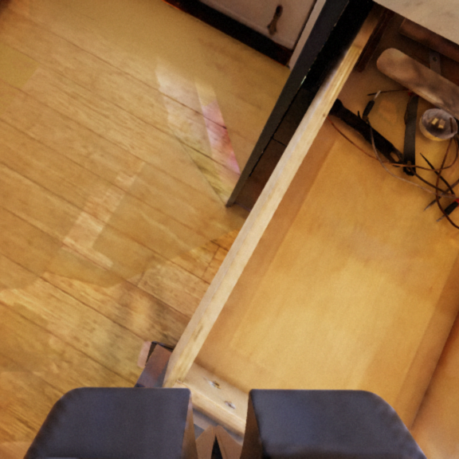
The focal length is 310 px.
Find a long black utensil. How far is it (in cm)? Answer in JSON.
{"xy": [349, 116], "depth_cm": 37.1}
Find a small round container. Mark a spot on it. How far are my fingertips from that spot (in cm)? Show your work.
Where the fingertips would meet: at (214, 434), depth: about 13.9 cm
Small round container: at (440, 131), depth: about 37.9 cm
Ahead = object depth - fingertip depth = 37.9 - 13.9 = 24.0 cm
Right of the fingertips: about 28.9 cm
Down from the fingertips: about -21.2 cm
Straight-line distance = sqrt(ahead^2 + right^2 + down^2) = sqrt(24.0^2 + 28.9^2 + (-21.2)^2) = 43.1 cm
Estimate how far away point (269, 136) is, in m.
0.581
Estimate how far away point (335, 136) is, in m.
0.378
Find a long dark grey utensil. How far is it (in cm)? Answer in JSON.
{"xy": [411, 147], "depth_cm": 37.5}
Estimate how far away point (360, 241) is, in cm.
35.7
